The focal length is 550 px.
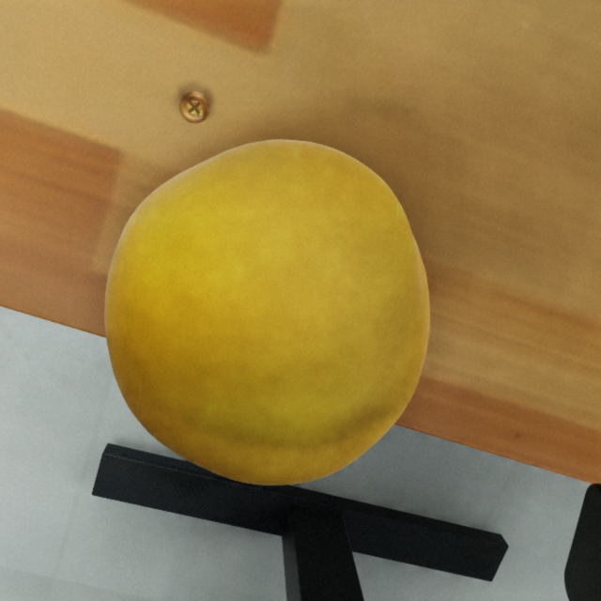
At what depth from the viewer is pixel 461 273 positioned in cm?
14.4

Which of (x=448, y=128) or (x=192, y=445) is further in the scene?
(x=448, y=128)

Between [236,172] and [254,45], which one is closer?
[236,172]

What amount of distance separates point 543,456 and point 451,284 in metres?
0.060

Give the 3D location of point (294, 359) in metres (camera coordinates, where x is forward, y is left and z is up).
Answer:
(0.081, 0.001, -0.009)

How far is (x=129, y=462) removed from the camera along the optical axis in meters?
0.740

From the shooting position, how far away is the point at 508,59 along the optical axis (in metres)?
0.131

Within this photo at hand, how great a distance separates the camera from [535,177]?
0.454 feet

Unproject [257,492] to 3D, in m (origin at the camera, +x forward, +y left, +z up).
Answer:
(0.768, 0.059, -0.267)

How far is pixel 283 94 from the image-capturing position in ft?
0.423

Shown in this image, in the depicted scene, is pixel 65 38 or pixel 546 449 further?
pixel 546 449

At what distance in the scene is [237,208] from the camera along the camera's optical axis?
0.082 meters

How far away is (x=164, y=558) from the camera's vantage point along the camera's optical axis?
828mm

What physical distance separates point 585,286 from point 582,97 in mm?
48

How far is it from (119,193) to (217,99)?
0.032 m

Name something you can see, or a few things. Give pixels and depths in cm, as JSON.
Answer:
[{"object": "yellow fruit", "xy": [281, 238], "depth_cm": 7.9}]

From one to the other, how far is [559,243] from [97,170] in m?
0.117

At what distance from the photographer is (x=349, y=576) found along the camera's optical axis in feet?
2.189
